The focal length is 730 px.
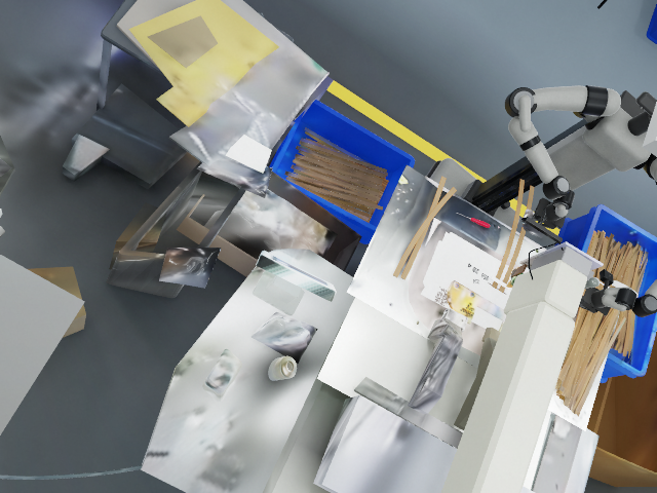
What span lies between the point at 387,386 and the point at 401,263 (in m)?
0.397

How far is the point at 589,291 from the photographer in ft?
7.846

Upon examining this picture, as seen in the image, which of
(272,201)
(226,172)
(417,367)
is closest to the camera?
(417,367)

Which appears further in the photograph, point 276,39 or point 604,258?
point 604,258

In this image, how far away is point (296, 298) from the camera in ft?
7.290

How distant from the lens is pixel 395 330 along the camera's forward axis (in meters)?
2.278

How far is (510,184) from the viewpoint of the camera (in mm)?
3048

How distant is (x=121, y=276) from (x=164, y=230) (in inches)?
12.02

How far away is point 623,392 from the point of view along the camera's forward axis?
3.553 metres

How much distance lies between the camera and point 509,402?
1897 millimetres

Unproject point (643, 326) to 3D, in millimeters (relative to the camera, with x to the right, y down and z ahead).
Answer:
(1280, 324, 2957)

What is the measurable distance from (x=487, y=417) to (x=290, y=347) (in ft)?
2.079

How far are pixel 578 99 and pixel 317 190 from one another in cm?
132.9

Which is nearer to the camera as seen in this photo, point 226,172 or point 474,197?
point 226,172

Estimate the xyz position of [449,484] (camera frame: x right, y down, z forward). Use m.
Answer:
(0.321, 0.632, 1.932)

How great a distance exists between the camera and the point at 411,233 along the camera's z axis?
7.830ft

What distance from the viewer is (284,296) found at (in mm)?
2251
